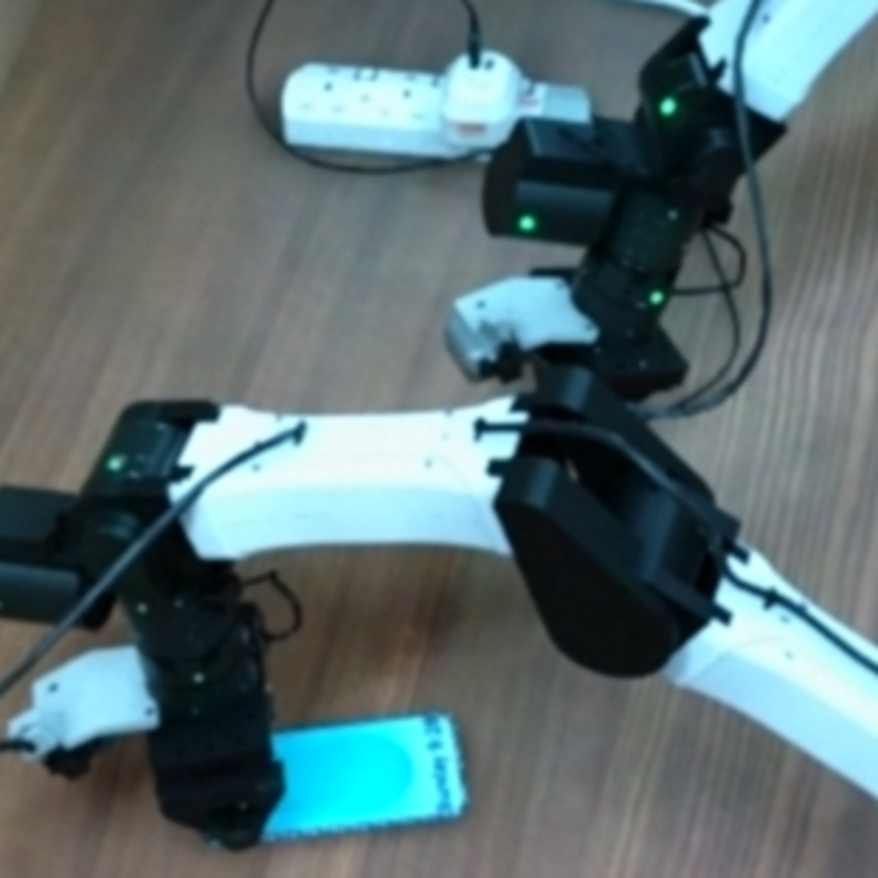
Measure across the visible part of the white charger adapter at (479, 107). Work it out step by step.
Physical size ≈ 5.5 cm
Edges: (479, 65), (479, 145)
Apparent size = 145 − 65 = 80 px
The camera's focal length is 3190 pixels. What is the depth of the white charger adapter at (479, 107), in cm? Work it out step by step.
Distance from the camera = focal length × physical size ÷ apparent size = 3190 × 5.5 ÷ 80 = 219.3 cm
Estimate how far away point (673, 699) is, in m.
1.832
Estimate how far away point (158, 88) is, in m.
2.221
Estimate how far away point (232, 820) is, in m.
1.719
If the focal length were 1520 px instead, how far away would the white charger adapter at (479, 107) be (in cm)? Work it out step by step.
Distance from the camera = focal length × physical size ÷ apparent size = 1520 × 5.5 ÷ 80 = 104.5 cm
